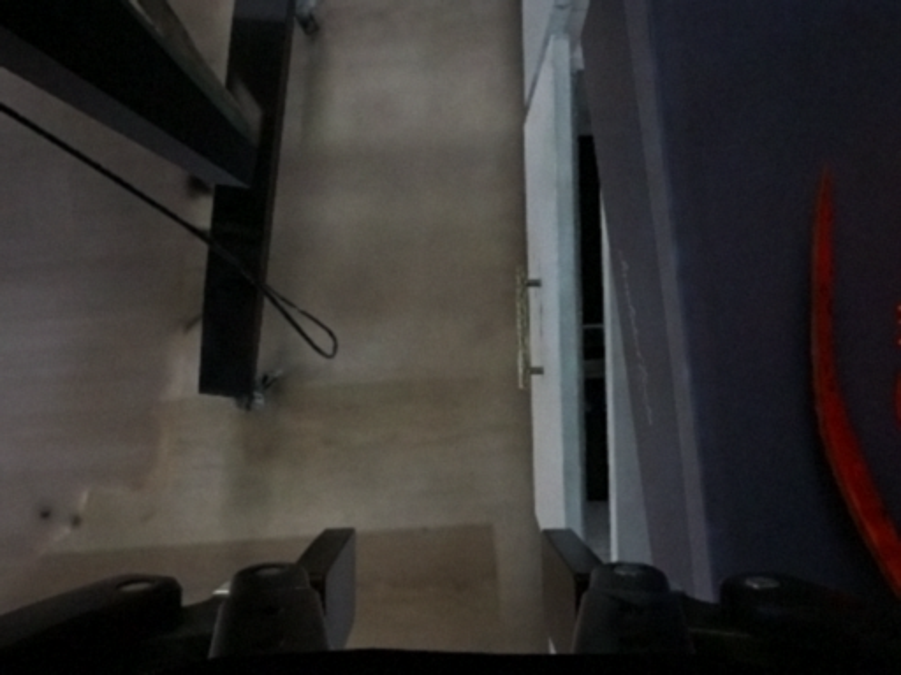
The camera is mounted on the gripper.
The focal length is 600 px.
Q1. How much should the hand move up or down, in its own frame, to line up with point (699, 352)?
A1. In the gripper frame, the vertical correction needed to align with point (699, 352) is 5.3 centimeters up.

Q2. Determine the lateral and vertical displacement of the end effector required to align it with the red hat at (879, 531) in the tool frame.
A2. 11.9 centimeters to the right and 0.3 centimeters up should do it.

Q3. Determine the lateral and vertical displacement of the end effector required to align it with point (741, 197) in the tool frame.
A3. Needs 8.2 centimeters to the right and 9.6 centimeters up to point at point (741, 197).

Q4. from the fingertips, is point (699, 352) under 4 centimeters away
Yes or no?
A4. No.

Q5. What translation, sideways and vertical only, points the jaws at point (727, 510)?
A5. The offset is 8.2 centimeters to the right and 0.6 centimeters up.

